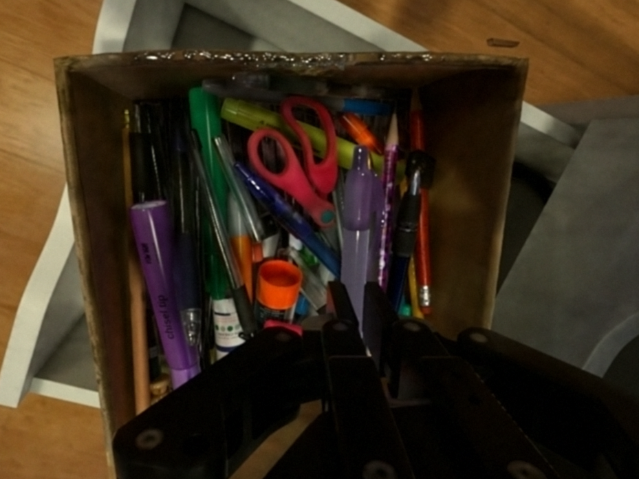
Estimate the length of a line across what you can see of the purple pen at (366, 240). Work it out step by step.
Physical size ≈ 1.5 cm
Endpoints: (343, 239), (380, 242)
Size in the image = √((380 − 343)² + (242 − 239)²) = 37 px
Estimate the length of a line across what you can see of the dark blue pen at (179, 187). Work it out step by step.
Physical size ≈ 13.8 cm
Endpoints: (173, 95), (192, 346)
Size in the image = √((192 − 173)² + (346 − 95)²) = 252 px
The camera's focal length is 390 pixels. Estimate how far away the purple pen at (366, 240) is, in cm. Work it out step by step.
Distance = focal length × physical size / size in the image = 390 × 1.5 / 37 = 15.8 cm
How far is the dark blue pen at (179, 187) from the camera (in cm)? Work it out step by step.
Distance = focal length × physical size / size in the image = 390 × 13.8 / 252 = 21.4 cm
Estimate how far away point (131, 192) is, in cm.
21.1
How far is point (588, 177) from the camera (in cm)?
25.1
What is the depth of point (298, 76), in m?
0.199
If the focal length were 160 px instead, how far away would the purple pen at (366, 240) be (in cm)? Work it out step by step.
Distance = focal length × physical size / size in the image = 160 × 1.5 / 37 = 6.5 cm
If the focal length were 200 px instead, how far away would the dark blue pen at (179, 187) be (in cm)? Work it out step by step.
Distance = focal length × physical size / size in the image = 200 × 13.8 / 252 = 11.0 cm
